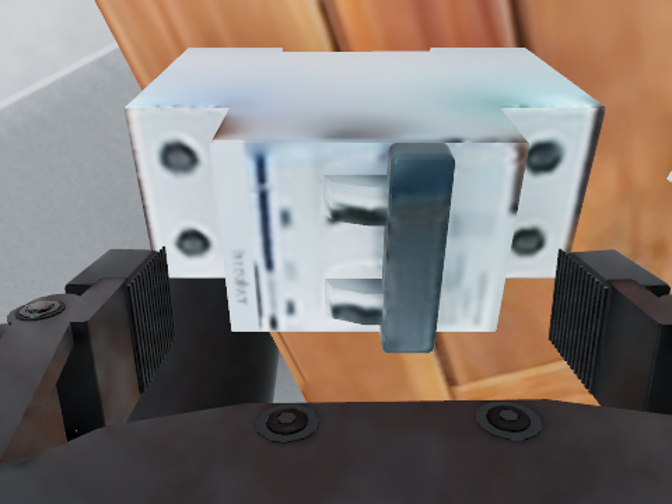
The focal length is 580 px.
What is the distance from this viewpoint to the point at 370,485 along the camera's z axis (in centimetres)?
3.7

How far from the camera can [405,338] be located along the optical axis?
104 mm

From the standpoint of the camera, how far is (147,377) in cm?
8.5

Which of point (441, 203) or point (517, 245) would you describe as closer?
point (441, 203)

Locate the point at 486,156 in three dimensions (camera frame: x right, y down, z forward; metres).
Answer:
(0.025, -0.016, 0.094)

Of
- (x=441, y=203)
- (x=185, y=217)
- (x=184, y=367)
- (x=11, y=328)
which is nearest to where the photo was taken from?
(x=11, y=328)

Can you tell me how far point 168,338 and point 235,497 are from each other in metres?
0.065

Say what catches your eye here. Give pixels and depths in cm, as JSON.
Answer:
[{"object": "circuit breaker", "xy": [410, 196], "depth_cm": 9.0}]

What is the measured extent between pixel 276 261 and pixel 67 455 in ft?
0.216

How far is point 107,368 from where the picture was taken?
72 mm

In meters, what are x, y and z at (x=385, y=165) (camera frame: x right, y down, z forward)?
(0.008, -0.014, 0.095)

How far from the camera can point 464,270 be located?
4.14 inches

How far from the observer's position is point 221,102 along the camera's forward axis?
111mm

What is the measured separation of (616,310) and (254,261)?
0.059 meters

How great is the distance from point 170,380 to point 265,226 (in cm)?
30.8

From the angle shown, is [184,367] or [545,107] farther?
[184,367]

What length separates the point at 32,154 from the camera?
496 mm

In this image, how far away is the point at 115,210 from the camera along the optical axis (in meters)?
0.524
